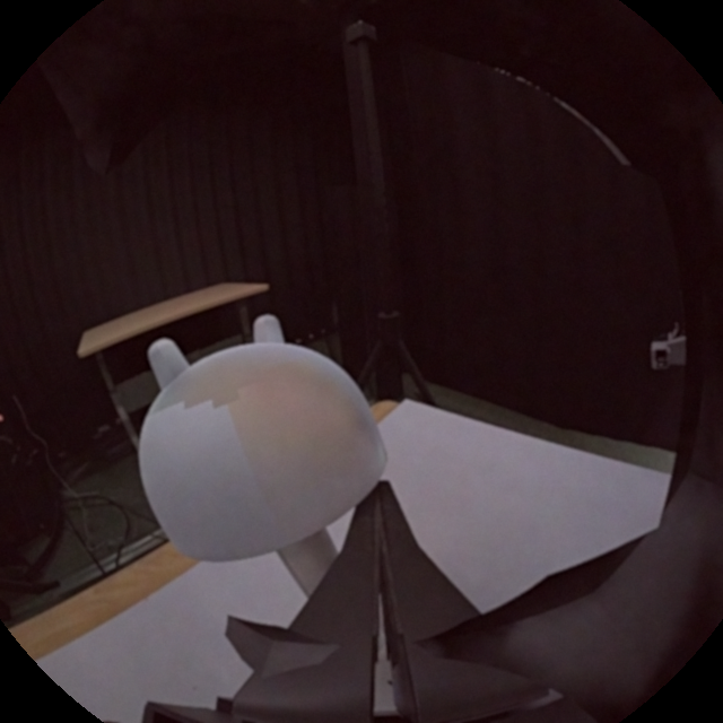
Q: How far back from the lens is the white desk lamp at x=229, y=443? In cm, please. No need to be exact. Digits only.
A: 7
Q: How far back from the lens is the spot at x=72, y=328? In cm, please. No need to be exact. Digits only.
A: 108
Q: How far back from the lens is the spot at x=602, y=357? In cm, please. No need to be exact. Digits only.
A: 93
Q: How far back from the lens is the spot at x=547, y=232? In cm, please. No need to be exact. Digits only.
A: 92
